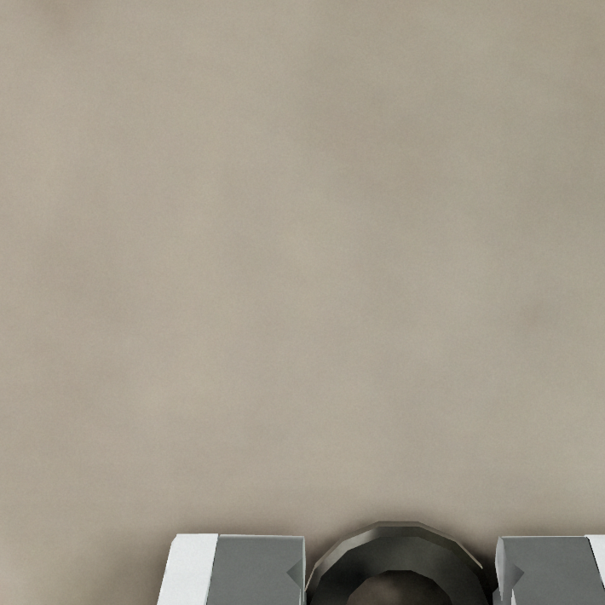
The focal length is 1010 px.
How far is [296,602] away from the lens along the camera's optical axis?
10.4 centimetres

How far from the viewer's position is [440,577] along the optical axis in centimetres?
11.9

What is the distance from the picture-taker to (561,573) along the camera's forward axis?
0.106 metres

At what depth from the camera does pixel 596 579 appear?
10.5 cm

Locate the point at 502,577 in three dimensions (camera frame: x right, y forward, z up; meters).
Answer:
(0.022, 0.112, -0.030)

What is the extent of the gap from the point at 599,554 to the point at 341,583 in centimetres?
3.0

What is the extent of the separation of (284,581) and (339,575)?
1.5 cm

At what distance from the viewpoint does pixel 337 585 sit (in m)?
0.120

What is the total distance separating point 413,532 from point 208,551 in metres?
0.025

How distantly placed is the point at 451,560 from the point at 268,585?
0.025 m

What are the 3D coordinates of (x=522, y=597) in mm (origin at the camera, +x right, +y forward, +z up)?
(23, 103, -30)

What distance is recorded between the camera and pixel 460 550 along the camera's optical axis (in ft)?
0.392

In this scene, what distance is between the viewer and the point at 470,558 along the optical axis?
12.0 centimetres

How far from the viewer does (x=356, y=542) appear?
0.120 meters

